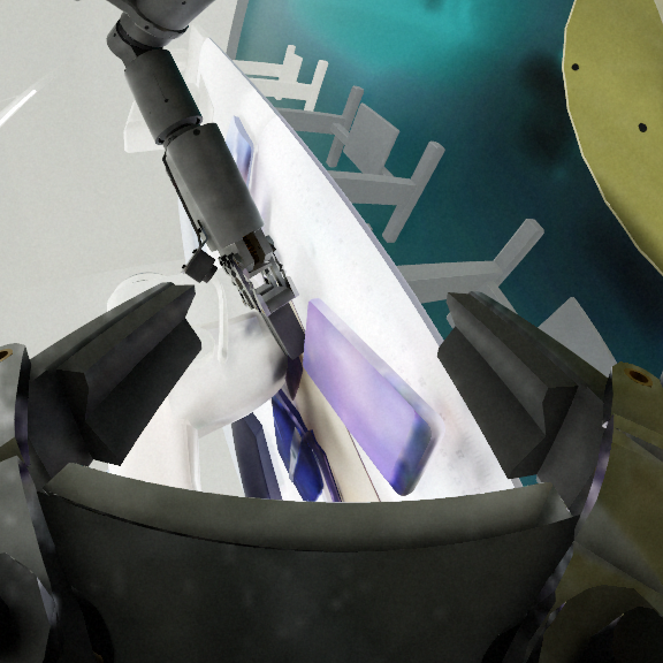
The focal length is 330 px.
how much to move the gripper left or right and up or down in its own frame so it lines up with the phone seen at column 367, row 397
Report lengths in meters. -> right by 0.029 meters and down by 0.092 meters
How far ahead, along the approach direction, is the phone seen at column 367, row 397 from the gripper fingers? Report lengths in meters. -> approx. 0.080 meters
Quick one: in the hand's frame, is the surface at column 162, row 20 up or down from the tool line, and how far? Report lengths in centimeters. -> up by 20.5 centimeters
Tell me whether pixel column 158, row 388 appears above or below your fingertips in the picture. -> below
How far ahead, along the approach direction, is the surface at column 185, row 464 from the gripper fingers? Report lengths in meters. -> approx. 0.089 meters
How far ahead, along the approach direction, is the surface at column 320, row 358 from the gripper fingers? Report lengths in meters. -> approx. 0.142 meters
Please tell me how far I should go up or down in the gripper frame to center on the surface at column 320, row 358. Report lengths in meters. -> down by 0.095 meters
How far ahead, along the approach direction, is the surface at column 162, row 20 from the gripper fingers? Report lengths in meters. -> approx. 0.132 meters
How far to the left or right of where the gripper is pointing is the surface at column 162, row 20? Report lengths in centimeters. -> left by 13.0 centimeters
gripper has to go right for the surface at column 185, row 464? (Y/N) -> N
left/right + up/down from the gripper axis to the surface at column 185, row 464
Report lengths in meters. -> left by 0.128 meters and down by 0.178 meters
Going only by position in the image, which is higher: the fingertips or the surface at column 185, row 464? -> the fingertips
